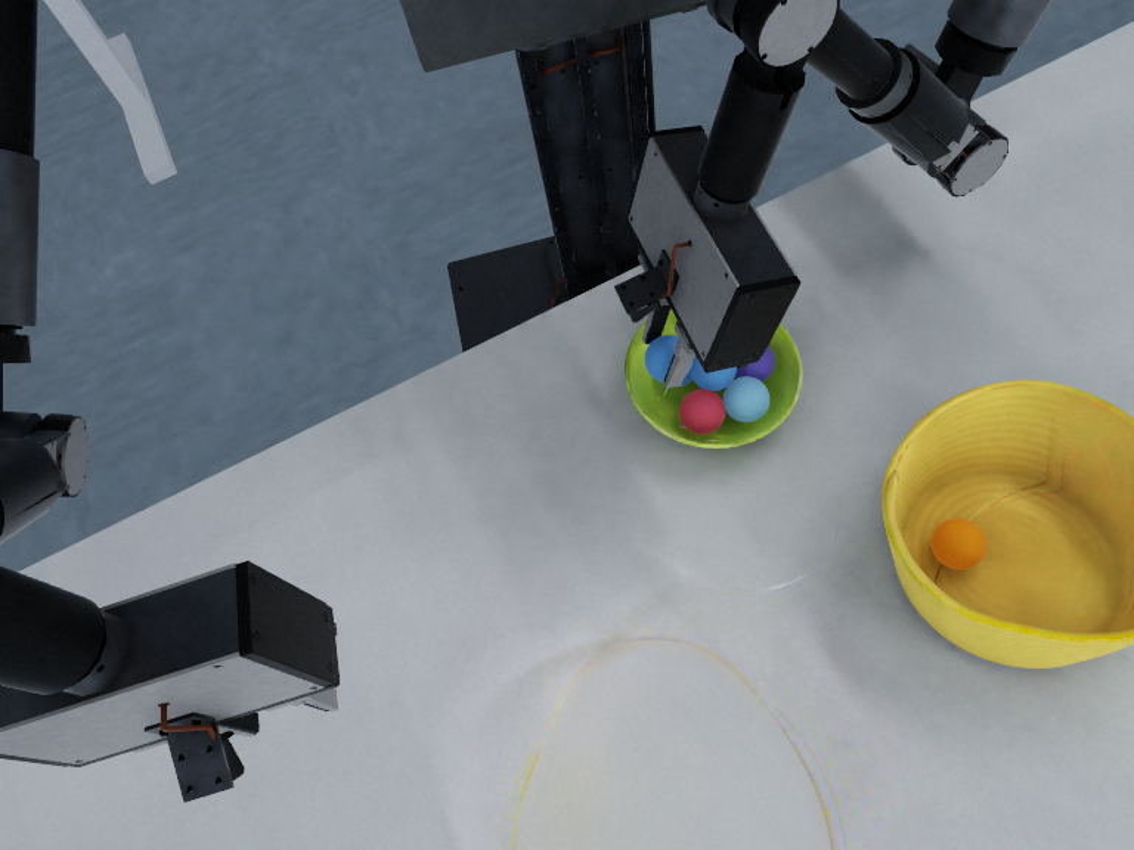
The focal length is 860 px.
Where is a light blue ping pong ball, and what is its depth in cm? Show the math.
Location: (752, 391)
Opposite edges: (723, 399), (769, 399)
Span in the image = 769 - 723 = 46 px
True span: about 3.8 cm
Depth = focal length * true span / span in the image = 860 * 3.8 / 46 = 71.0 cm
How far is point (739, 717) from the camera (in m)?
0.65
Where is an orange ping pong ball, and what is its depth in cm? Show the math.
Location: (954, 545)
Opposite edges: (959, 518), (959, 569)
Span in the image = 569 - 518 = 51 px
True span: about 3.9 cm
Depth = focal length * true span / span in the image = 860 * 3.9 / 51 = 65.8 cm
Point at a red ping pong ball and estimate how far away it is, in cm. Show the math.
Location: (706, 418)
Opposite edges: (679, 411), (724, 411)
Span in the image = 724 - 679 = 45 px
True span: about 3.9 cm
Depth = focal length * true span / span in the image = 860 * 3.9 / 45 = 74.5 cm
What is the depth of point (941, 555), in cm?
65.5
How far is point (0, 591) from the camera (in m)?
0.32
